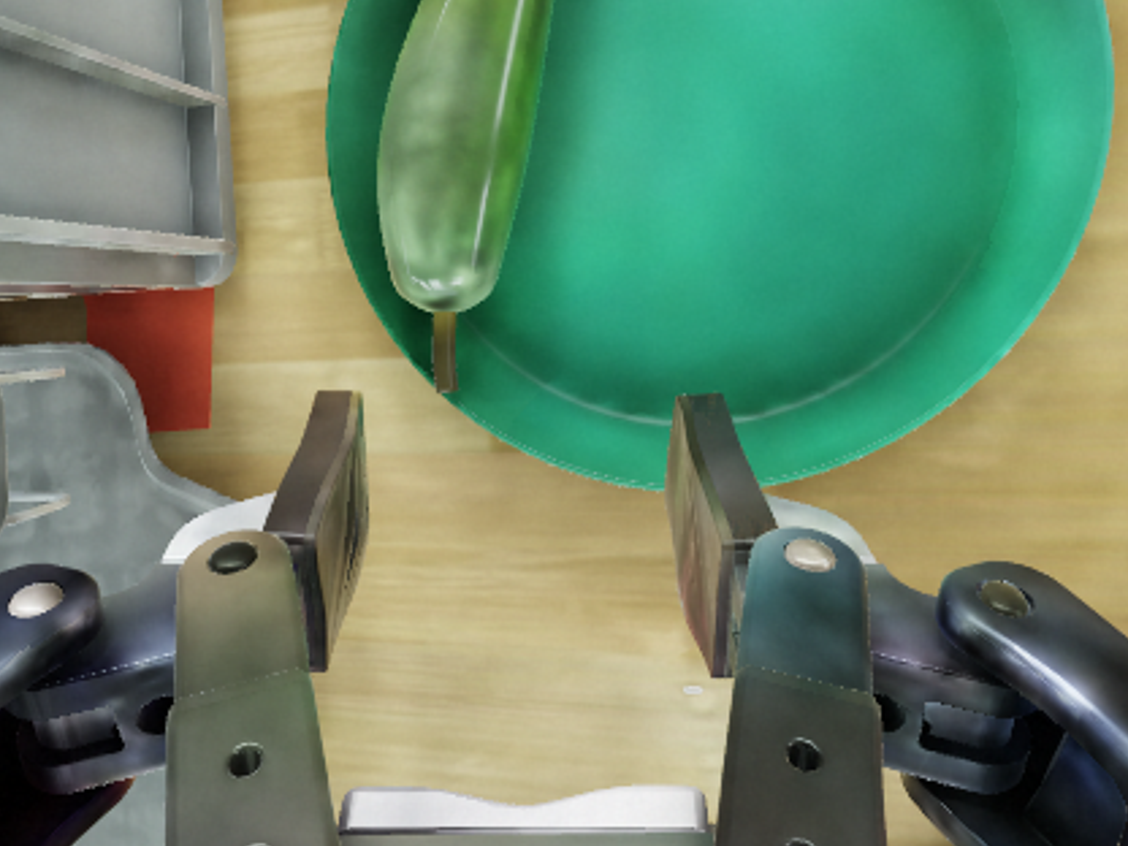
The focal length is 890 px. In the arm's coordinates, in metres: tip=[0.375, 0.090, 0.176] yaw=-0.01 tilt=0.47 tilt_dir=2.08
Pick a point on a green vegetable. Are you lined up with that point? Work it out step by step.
Green vegetable: at (435, 215)
Going straight down, the gripper lands at: (600, 388)
Gap right in the image ≈ -0.034 m
Gap up in the image ≈ 0.044 m
Image right, in the arm's axes = (cos(yaw), sin(yaw)) = (cos(-0.01), sin(-0.01)) = (1.000, -0.010)
Image up, in the arm's axes = (-sin(yaw), cos(yaw)) = (0.010, 1.000)
Move = gap right · image right + gap up · image up = -0.034 · (1.000, -0.010) + 0.044 · (0.010, 1.000) = (-0.034, 0.044) m
Goal = tip + move = (0.375, 0.090) + (-0.034, 0.044) = (0.341, 0.134) m
Distance to move = √((-0.034)² + 0.044²) = 0.056 m
Lined up (within 0.02 m)? 0.056 ≥ 0.02, so no
